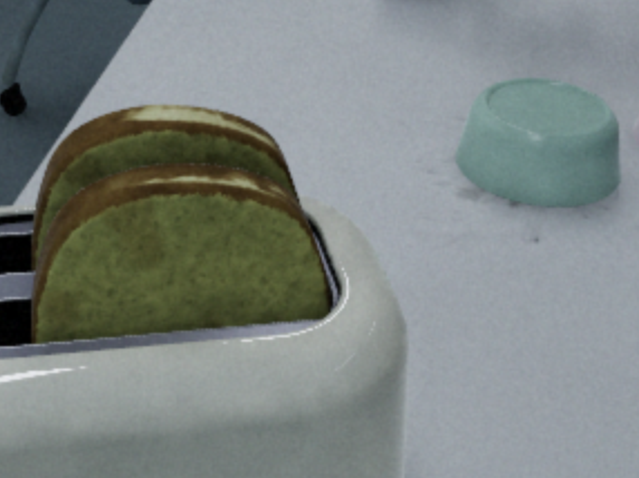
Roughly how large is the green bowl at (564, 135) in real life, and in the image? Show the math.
Real size ≈ 10.8 cm
Edges: (458, 142), (618, 142)
Size in pixels = 618 - 458 = 160 px
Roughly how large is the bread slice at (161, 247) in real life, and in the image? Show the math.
Real size ≈ 9.3 cm
Edges: (38, 259), (312, 234)
Size in pixels = √((312 - 38)² + (259 - 234)²) = 275 px
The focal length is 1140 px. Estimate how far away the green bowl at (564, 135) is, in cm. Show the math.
Depth = focal length · real size / size in pixels = 1140 · 10.8 / 160 = 77.0 cm
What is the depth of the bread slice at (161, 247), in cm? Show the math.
Depth = focal length · real size / size in pixels = 1140 · 9.3 / 275 = 38.6 cm
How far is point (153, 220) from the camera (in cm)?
38.1
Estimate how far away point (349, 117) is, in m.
0.877
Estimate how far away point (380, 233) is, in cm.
73.4
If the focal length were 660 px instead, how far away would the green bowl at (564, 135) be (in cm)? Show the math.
Depth = focal length · real size / size in pixels = 660 · 10.8 / 160 = 44.6 cm
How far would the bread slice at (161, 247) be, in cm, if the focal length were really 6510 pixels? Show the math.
Depth = focal length · real size / size in pixels = 6510 · 9.3 / 275 = 220.2 cm
